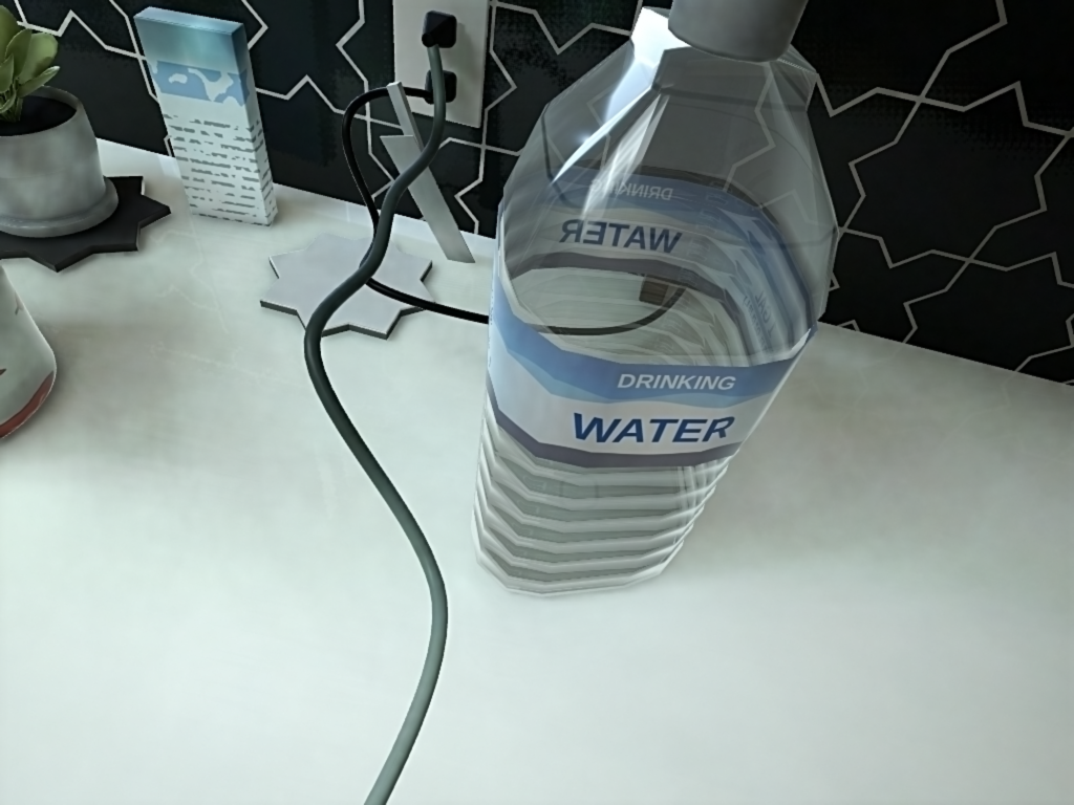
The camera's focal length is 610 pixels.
- Would you mind estimating how wide the large clear water bottle at pixel (x=647, y=389) is? Report lengths in inches. Roughly is fine. Just the number.
= 5
- The black star tile at pixel (x=138, y=217) and the large clear water bottle at pixel (x=647, y=389): which is further from the camera?
= black star tile
- I'd like to know the width of the slim carton at pixel (x=214, y=186). Report lengths in inches. Roughly is fine. Just the number.
= 3
- how far the slim carton at pixel (x=214, y=186) from the large clear water bottle at pixel (x=647, y=389)
Report lengths in inches. Roughly is fine. Just the number.
= 19
